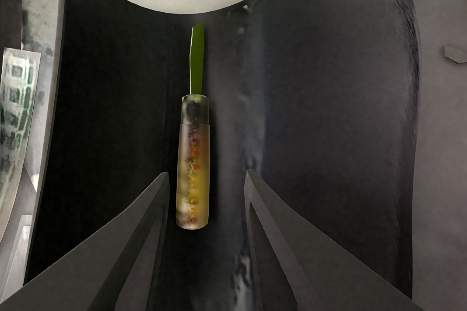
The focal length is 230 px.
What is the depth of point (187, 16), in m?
0.205
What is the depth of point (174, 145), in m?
0.199
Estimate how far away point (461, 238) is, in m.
0.175
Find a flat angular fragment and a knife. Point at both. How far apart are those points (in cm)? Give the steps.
Flat angular fragment: pixel (460, 57), depth ≈ 17.9 cm
Knife: pixel (194, 117), depth ≈ 17.5 cm
Offset across the image ≈ 21.4 cm
Depth offset = 17.9 - 17.5 = 0.4 cm
Total distance = √(offset across the image² + depth offset²) = √(21.4² + 0.4²) = 21.4 cm
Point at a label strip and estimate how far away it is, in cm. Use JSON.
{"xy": [16, 114], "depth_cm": 22.3}
